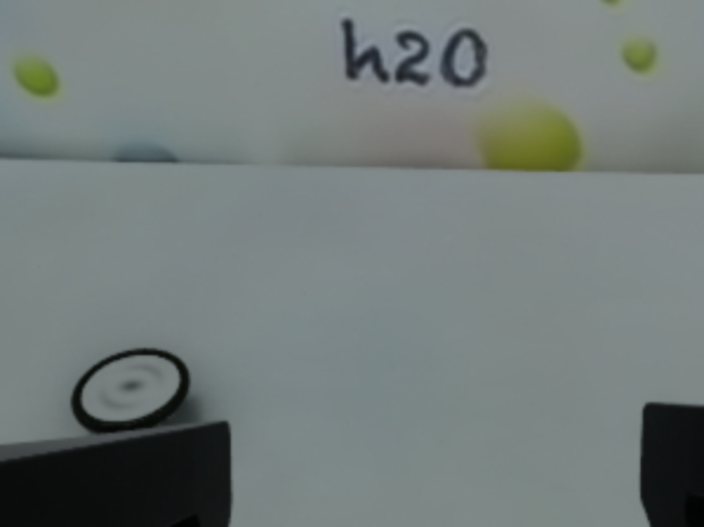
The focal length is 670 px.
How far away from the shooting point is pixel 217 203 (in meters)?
0.345

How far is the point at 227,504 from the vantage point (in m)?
0.099

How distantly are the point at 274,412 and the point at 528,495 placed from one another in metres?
0.084

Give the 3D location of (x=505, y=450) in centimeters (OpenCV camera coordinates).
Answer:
(4.9, 5.7, 21.0)

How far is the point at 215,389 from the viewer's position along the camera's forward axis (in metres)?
0.238

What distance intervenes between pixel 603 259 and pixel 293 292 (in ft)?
0.452

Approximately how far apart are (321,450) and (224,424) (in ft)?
0.406

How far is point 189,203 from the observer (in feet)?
1.135

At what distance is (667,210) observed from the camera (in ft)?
1.061

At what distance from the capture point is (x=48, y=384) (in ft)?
0.802

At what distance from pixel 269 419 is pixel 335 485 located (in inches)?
1.34

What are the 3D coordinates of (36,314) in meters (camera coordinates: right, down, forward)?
(-0.122, 0.018, 0.277)

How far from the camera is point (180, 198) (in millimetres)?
351

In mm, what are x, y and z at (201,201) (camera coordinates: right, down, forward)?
(-75, -34, 348)

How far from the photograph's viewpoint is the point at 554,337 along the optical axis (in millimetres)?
251

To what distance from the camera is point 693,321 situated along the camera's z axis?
255 mm
